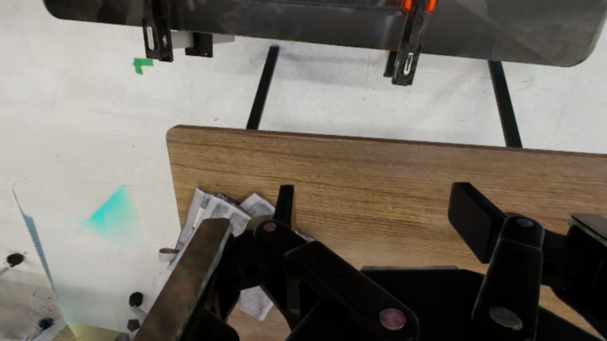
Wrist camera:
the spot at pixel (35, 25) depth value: 113.0 centimetres
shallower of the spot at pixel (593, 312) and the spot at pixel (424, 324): The spot at pixel (424, 324)
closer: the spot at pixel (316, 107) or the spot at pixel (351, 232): The spot at pixel (351, 232)
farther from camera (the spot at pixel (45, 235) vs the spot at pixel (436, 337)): The spot at pixel (45, 235)
